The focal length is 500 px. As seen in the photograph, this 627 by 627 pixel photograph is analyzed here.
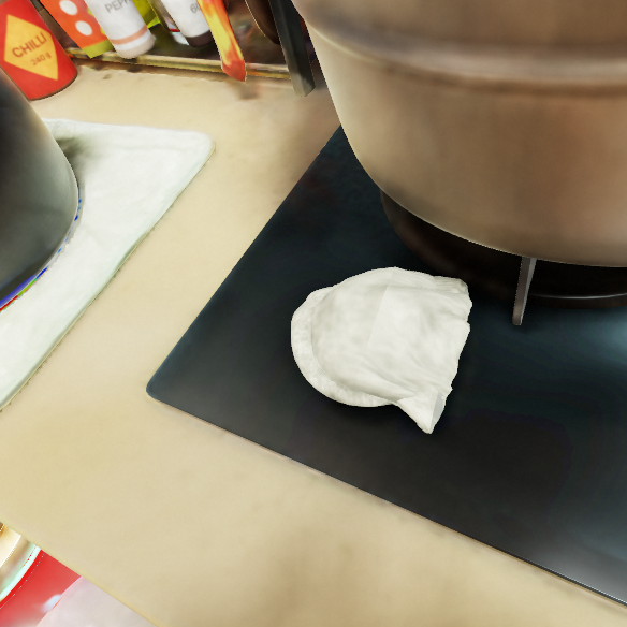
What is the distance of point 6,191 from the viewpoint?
0.337m

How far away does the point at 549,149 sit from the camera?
12.9 centimetres

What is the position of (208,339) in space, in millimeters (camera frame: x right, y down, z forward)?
(-56, 14, 300)

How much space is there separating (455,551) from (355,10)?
0.666ft

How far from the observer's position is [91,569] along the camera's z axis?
0.255m

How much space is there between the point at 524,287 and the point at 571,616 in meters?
0.136

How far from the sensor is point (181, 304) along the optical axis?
333 millimetres

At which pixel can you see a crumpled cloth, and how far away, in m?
(392,320), 0.219 m

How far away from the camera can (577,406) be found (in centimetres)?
21.2

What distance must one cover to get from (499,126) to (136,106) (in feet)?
1.481

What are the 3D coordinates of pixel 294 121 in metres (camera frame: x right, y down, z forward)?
(-0.012, -0.160, 0.415)

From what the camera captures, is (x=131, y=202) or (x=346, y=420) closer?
(x=346, y=420)

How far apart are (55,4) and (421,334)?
512mm

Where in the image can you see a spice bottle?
(127,28)

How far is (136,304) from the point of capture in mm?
345

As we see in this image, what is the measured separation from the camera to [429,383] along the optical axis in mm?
218

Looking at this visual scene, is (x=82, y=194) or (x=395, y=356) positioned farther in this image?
(x=82, y=194)

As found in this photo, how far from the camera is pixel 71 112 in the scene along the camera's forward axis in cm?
52.9

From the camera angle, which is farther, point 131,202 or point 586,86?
point 131,202
